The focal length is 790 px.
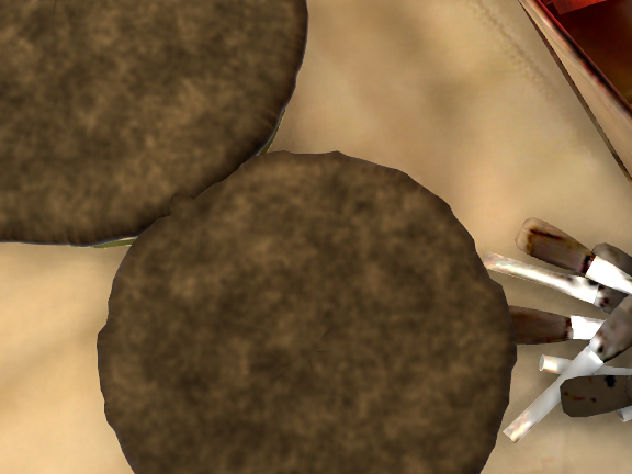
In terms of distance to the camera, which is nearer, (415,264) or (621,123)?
(415,264)

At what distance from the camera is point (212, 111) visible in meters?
0.144

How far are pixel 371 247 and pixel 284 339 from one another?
0.022m

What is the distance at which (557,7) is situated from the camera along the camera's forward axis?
0.184 m

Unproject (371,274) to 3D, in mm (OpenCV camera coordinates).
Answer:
(10, 7, 140)

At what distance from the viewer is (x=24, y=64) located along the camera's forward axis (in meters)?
0.145

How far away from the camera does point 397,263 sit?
0.462 feet

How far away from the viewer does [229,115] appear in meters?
0.144

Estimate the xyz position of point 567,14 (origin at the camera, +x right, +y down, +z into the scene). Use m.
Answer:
(0.062, -0.055, 0.195)

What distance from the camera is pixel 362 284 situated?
0.139 m

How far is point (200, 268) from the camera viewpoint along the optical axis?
0.140 meters

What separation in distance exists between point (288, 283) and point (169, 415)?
0.100 feet

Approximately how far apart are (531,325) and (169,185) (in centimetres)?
9.0

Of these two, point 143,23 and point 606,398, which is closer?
point 143,23

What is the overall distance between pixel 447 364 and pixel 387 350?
0.011m

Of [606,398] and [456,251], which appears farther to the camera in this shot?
[606,398]

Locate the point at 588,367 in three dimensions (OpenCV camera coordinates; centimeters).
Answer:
(6.1, 2.9, 17.7)

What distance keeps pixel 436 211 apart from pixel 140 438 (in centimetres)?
6.5

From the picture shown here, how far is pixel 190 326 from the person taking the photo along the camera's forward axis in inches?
5.42

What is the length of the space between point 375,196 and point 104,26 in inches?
2.30

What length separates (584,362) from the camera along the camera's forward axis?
0.582 feet
